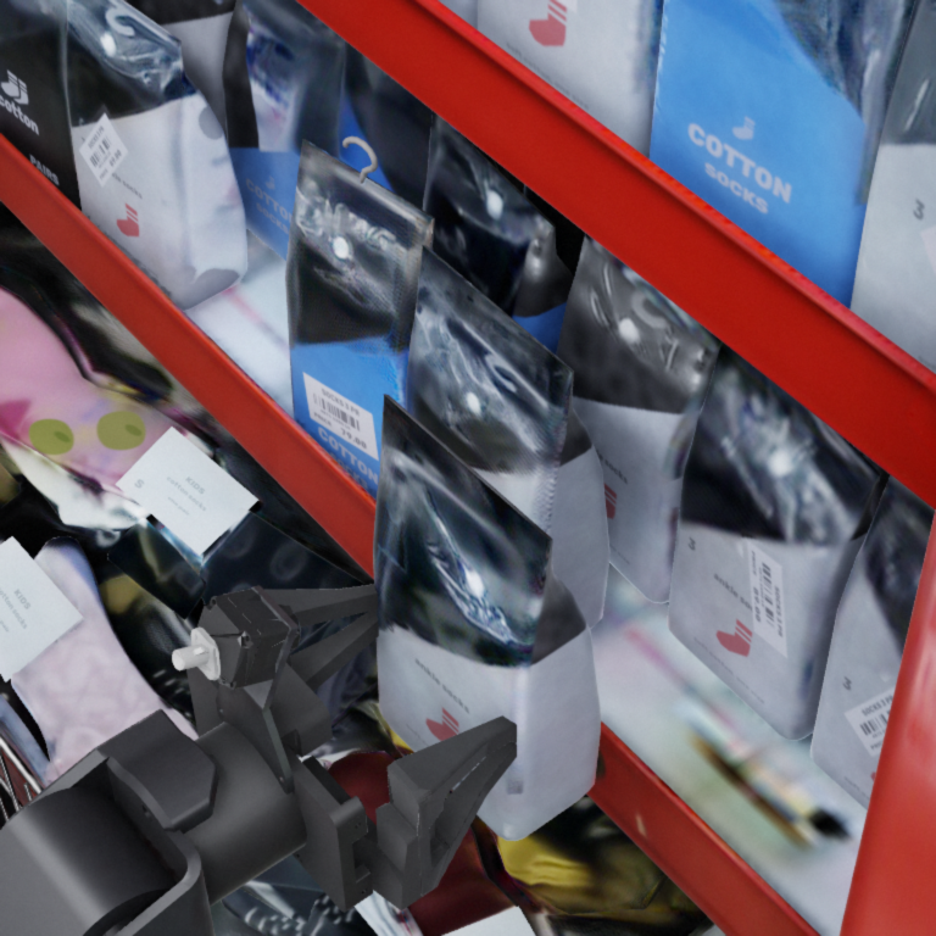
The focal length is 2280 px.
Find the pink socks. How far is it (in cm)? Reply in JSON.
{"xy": [65, 405], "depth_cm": 152.3}
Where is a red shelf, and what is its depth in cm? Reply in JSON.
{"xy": [789, 339], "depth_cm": 76.2}
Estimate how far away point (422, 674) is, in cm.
92.8
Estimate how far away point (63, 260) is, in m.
1.29
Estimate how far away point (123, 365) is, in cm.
158.0
